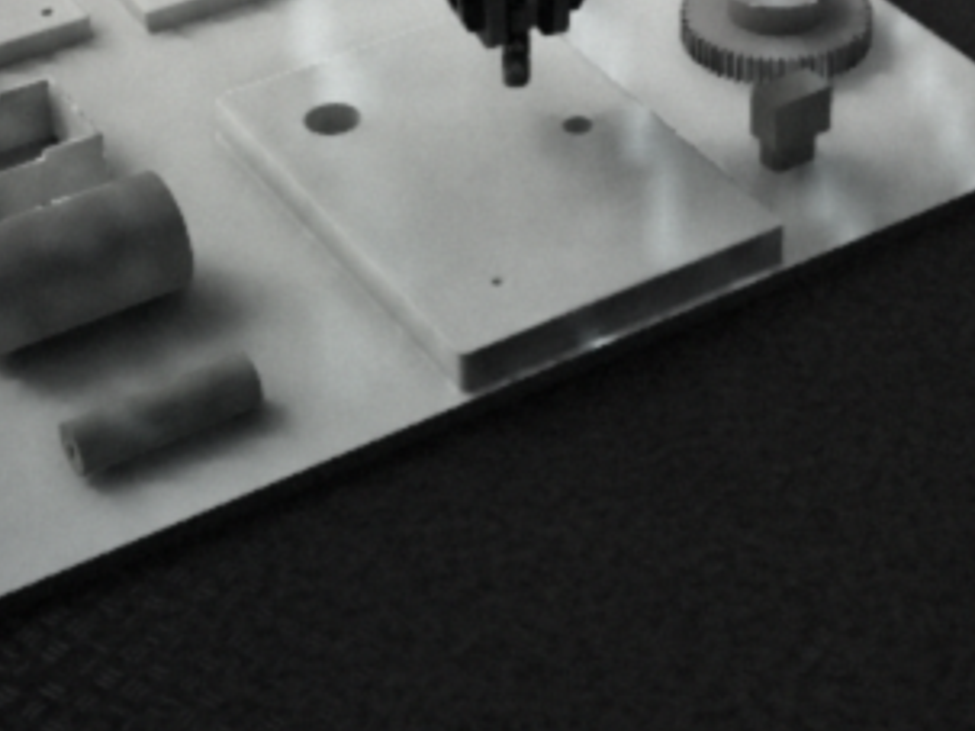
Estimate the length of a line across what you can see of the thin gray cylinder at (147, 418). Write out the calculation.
Real size ≈ 5.2 cm
Opposite edges: (64, 453), (256, 374)
Size in pixels = √((256 - 64)² + (453 - 374)²) = 208 px
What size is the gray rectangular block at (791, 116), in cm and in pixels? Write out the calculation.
Real size ≈ 2.9 cm
Opposite edges: (791, 74), (791, 170)
Size in pixels = 170 - 74 = 96 px
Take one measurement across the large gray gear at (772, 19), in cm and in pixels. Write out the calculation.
Real size ≈ 6.2 cm
Opposite edges: (678, 28), (871, 11)
Size in pixels = √((871 - 678)² + (28 - 11)²) = 194 px
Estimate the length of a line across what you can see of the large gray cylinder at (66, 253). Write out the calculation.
Real size ≈ 3.4 cm
Opposite edges: (48, 203), (90, 321)
Size in pixels = √((90 - 48)² + (321 - 203)²) = 125 px
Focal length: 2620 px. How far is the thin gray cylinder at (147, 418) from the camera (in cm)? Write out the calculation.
Distance from the camera = focal length · real size / size in pixels = 2620 · 5.2 / 208 = 65.5 cm
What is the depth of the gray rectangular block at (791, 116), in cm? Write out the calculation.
Distance from the camera = focal length · real size / size in pixels = 2620 · 2.9 / 96 = 79.1 cm
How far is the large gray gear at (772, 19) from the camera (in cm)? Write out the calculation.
Distance from the camera = focal length · real size / size in pixels = 2620 · 6.2 / 194 = 83.7 cm
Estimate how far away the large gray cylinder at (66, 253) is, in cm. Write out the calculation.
Distance from the camera = focal length · real size / size in pixels = 2620 · 3.4 / 125 = 71.3 cm
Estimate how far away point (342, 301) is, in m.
0.72
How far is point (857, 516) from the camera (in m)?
0.66
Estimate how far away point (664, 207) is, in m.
0.74
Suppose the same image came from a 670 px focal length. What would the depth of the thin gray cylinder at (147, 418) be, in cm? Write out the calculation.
Distance from the camera = focal length · real size / size in pixels = 670 · 5.2 / 208 = 16.8 cm
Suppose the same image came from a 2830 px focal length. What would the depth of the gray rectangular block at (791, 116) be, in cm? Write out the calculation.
Distance from the camera = focal length · real size / size in pixels = 2830 · 2.9 / 96 = 85.5 cm
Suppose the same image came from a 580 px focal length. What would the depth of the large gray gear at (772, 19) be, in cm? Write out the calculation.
Distance from the camera = focal length · real size / size in pixels = 580 · 6.2 / 194 = 18.5 cm
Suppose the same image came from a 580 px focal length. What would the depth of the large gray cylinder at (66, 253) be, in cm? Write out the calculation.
Distance from the camera = focal length · real size / size in pixels = 580 · 3.4 / 125 = 15.8 cm
